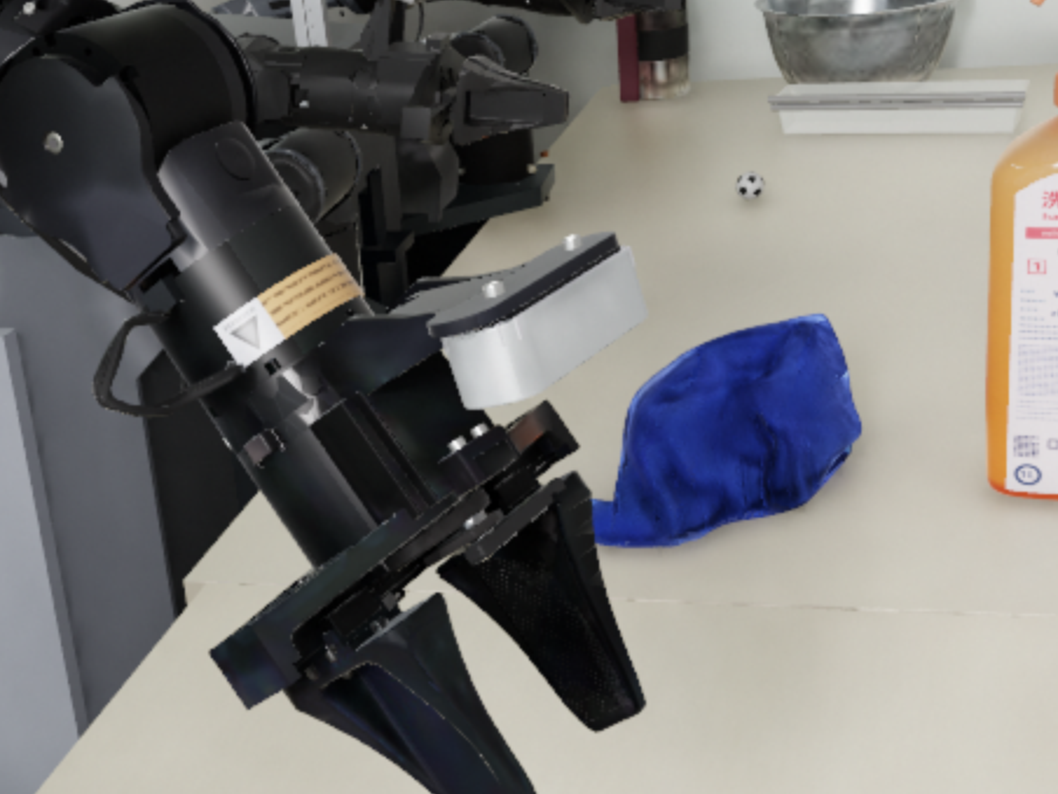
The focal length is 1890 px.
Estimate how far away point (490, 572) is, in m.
0.58
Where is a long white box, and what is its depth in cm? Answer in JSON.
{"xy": [841, 101], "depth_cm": 190.4}
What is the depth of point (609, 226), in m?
1.73
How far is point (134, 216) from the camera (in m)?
0.53
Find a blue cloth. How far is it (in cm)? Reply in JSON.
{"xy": [778, 382], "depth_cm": 116.1}
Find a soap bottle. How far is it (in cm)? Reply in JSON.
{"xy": [1054, 279], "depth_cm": 104.6}
